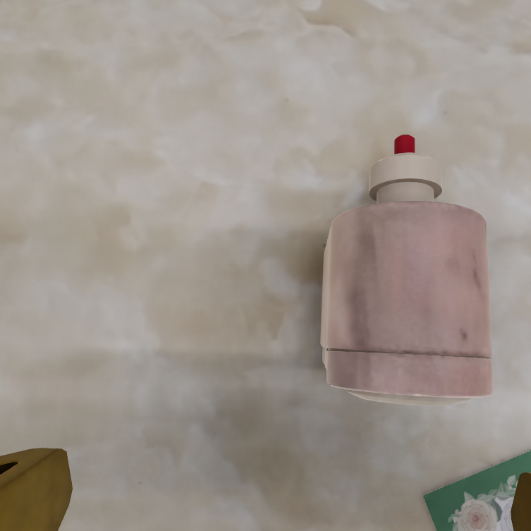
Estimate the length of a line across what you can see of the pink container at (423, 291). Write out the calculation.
Physical size ≈ 5.8 cm
Edge pixels: (323, 272), (488, 269)
Apparent size = sqrt((488 - 323)^2 + (272 - 269)^2) = 165 px
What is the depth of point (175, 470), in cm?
20.3
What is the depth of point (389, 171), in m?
0.154
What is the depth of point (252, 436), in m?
0.205
